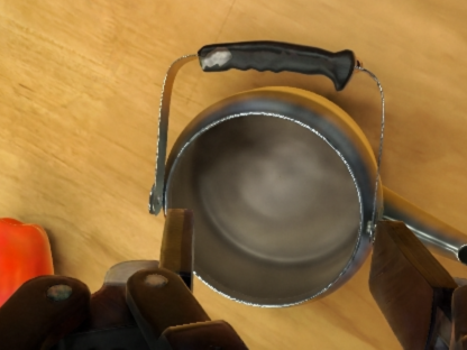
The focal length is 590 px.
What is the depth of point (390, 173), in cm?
33.6
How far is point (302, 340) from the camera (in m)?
0.362
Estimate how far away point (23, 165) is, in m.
0.409
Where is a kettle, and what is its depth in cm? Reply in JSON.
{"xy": [253, 210], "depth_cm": 36.1}
